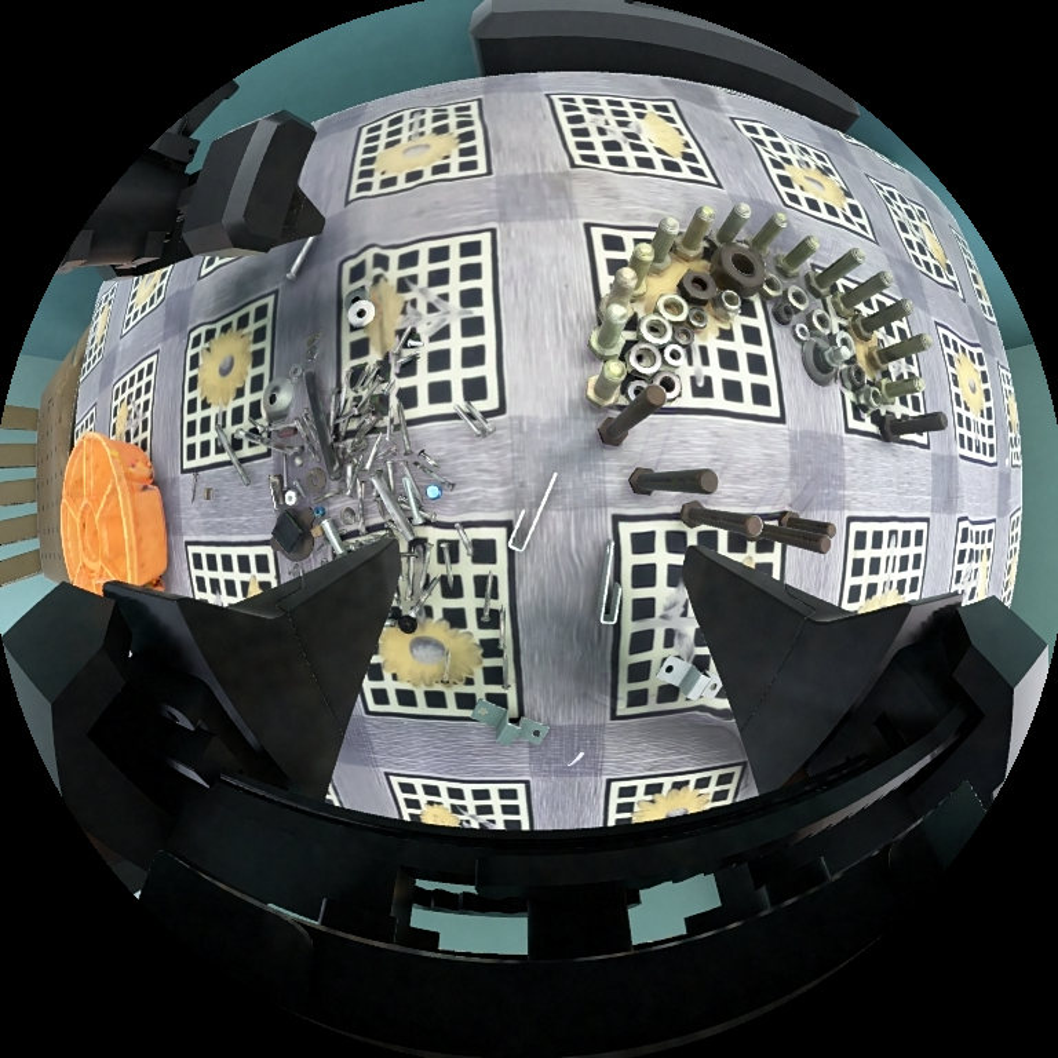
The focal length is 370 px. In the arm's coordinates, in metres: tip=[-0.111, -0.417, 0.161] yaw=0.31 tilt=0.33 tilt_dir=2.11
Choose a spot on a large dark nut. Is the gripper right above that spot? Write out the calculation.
Large dark nut: pixel (733, 259)
Going straight down, the gripper lands at: (547, 526)
Error right in the image ≈ 0.113 m
Error up in the image ≈ 0.173 m
Image right, in the arm's axes = (cos(yaw), sin(yaw)) = (cos(0.31), sin(0.31)) = (0.952, 0.305)
Image up, in the arm's axes = (-sin(yaw), cos(yaw)) = (-0.305, 0.952)
Move = error right × image right + error up × image up = 0.113 × (0.952, 0.305) + 0.173 × (-0.305, 0.952) = (0.055, 0.199) m
New position = tip + move = (-0.111, -0.417) + (0.055, 0.199) = (-0.056, -0.218) m
Length of the move = √(0.055² + 0.199²) = 0.206 m
Lined up (within 0.02 m)? 0.206 ≥ 0.02, so no
